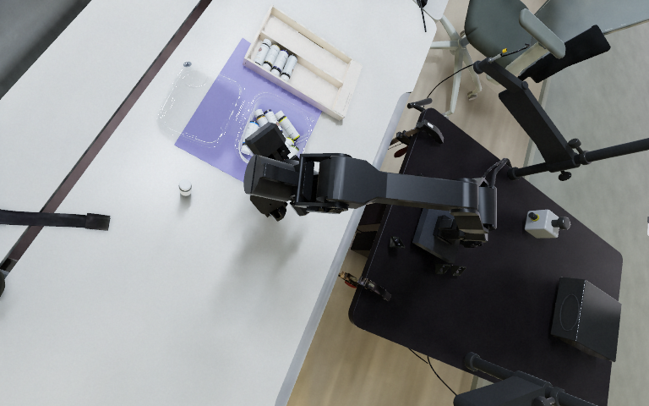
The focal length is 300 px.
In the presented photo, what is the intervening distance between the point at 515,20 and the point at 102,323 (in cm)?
231.5

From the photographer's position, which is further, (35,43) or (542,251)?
(542,251)

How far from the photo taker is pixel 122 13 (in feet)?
2.06

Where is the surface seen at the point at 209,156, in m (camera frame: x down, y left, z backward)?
(-0.105, 0.259, -0.663)

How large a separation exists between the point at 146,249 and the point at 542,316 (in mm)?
1243

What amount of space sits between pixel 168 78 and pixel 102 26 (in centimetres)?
15.2

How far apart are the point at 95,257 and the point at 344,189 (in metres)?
0.51

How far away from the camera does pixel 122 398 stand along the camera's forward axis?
549 mm

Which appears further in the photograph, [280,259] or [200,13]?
[200,13]

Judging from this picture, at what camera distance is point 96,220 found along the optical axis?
56.3cm

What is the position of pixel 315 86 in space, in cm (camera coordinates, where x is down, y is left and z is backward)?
(-31.3, 2.4, -79.5)

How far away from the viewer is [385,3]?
0.94 meters

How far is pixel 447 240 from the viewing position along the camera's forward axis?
818 millimetres

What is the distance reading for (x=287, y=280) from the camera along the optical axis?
27.71 inches

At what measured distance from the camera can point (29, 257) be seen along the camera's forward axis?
0.52m

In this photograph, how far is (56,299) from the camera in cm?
52.8

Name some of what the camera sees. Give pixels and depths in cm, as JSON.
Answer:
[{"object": "clear container", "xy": [215, 101], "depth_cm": 65.7}, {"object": "wooden tray", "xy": [337, 81], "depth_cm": 80.1}, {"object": "small desktop computer", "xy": [598, 331], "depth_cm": 100.1}]

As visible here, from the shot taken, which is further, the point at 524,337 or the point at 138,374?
the point at 524,337
